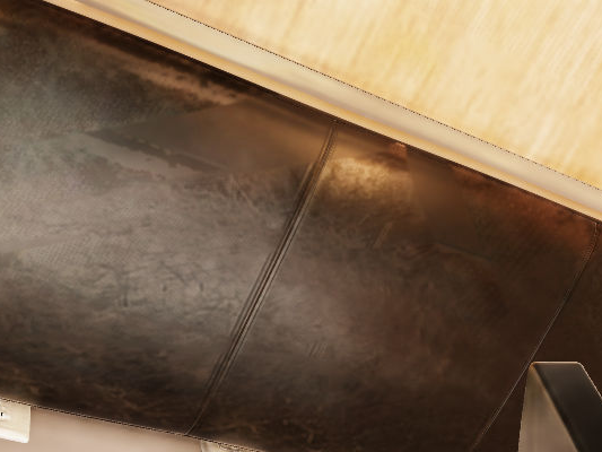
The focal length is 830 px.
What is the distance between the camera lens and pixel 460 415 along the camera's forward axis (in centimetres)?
111.4

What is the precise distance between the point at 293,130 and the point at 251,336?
0.825ft

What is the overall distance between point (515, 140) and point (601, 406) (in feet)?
4.703

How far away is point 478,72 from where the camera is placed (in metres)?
1.414

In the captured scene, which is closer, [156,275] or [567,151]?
[156,275]

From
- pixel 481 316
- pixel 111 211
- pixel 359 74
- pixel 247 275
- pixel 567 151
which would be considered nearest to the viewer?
pixel 111 211

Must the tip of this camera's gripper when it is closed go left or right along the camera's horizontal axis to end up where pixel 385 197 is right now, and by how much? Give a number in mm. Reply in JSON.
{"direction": "right", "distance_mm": 107}

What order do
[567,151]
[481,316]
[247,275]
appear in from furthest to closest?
1. [567,151]
2. [481,316]
3. [247,275]

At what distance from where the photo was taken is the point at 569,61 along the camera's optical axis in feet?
4.762

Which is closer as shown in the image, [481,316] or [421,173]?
[421,173]

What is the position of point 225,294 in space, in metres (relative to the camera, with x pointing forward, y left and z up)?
(0.944, 0.086, -0.078)

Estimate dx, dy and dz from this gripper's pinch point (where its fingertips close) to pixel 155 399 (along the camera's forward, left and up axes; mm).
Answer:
(852, 163, -184)

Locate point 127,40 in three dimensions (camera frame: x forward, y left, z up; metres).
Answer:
(0.823, 0.173, 0.185)

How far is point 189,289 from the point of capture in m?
0.929

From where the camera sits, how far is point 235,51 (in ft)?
3.548

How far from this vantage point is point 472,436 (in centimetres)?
113.9

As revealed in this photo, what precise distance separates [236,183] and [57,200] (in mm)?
188

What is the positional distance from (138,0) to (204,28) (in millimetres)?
98

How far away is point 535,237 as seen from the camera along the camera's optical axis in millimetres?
1036

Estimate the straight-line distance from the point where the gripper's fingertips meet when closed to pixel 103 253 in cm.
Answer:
77.8

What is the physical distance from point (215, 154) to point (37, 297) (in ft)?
0.806

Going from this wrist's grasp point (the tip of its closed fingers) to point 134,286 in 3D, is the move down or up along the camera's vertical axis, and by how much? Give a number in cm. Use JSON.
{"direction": "down", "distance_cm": 4.3}

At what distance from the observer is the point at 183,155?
86.8 centimetres

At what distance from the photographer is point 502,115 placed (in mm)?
1460

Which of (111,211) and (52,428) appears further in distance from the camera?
(52,428)

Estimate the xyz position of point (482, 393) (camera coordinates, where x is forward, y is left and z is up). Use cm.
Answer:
(110.7, -24.1, -22.3)

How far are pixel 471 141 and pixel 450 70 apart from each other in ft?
0.507
